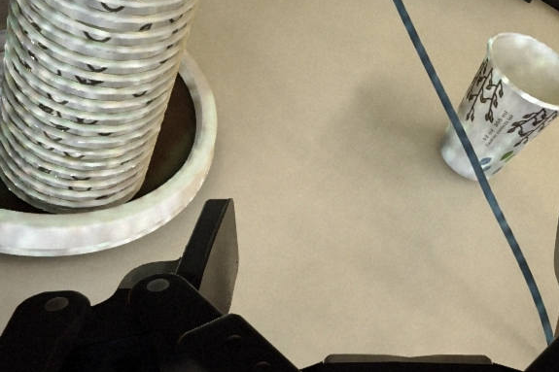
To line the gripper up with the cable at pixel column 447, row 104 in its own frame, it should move 5 centimeters to the right and 9 centimeters down.
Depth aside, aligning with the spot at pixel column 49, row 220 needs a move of 19 centimeters to the left and 11 centimeters down.
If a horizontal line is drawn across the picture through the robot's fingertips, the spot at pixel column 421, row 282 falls below it.
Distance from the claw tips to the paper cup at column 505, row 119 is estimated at 40 centimeters.
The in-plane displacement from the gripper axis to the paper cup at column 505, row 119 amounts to 10 centimeters to the right and 13 centimeters down.
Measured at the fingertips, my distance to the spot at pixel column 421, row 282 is 36 centimeters.
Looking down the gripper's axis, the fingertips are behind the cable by 31 centimeters.
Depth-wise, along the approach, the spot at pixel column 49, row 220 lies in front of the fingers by 18 centimeters.
